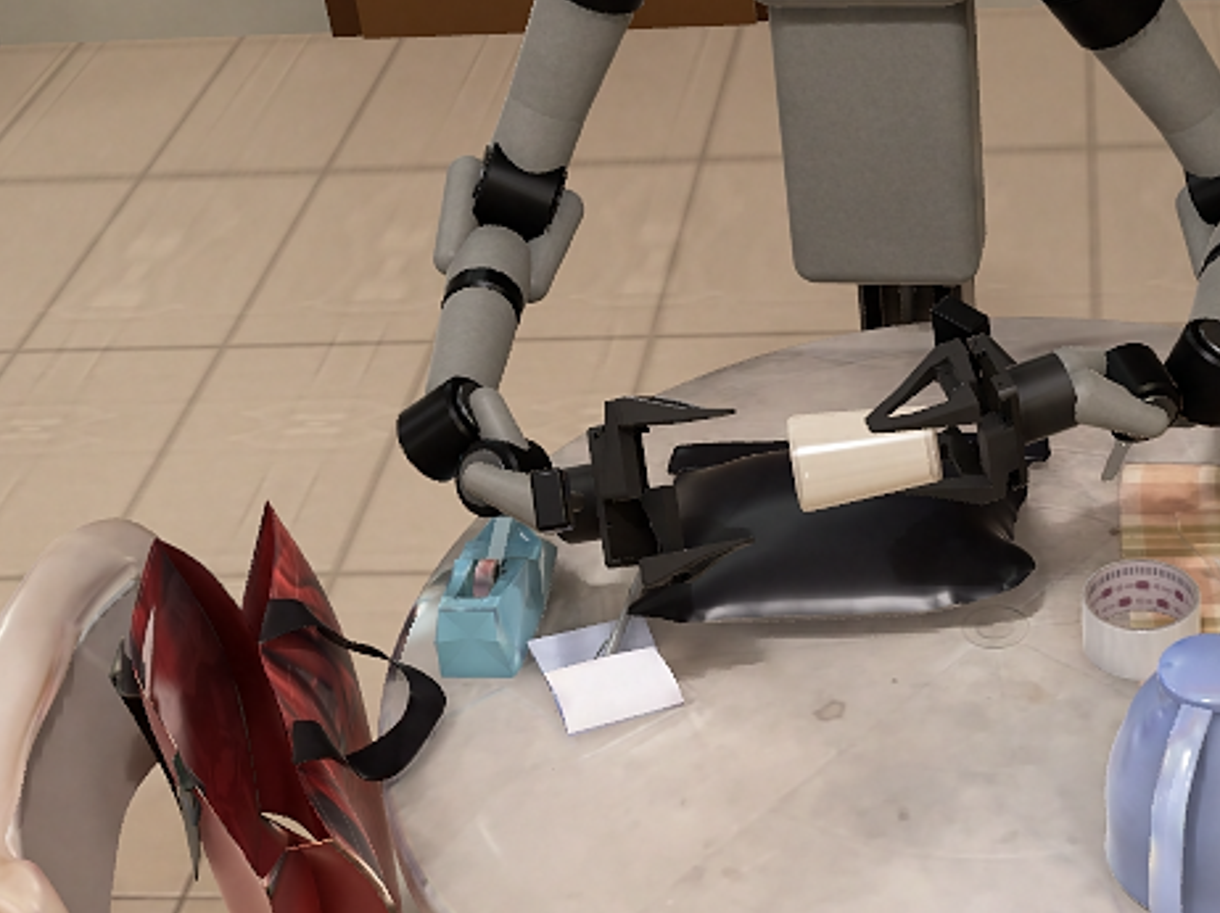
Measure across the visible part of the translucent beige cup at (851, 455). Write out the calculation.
Actual size ≈ 10.1 cm
Edge pixels: (792, 464), (937, 444)
Apparent size = √((937 − 792)² + (464 − 444)²) = 146 px
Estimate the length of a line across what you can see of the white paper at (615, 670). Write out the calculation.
Actual size ≈ 8.6 cm
Edge pixels: (549, 689), (662, 658)
Apparent size = √((662 − 549)² + (689 − 658)²) = 117 px
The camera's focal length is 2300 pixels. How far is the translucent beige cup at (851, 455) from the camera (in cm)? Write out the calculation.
Depth = focal length × actual size / apparent size = 2300 × 10.1 / 146 = 159.1 cm
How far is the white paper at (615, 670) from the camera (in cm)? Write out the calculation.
Depth = focal length × actual size / apparent size = 2300 × 8.6 / 117 = 169.1 cm
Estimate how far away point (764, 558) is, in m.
1.780
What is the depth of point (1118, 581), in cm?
175.9
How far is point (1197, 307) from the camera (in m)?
1.738
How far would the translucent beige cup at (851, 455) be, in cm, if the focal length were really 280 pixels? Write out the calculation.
Depth = focal length × actual size / apparent size = 280 × 10.1 / 146 = 19.4 cm
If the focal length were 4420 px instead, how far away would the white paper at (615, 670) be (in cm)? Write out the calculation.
Depth = focal length × actual size / apparent size = 4420 × 8.6 / 117 = 324.9 cm
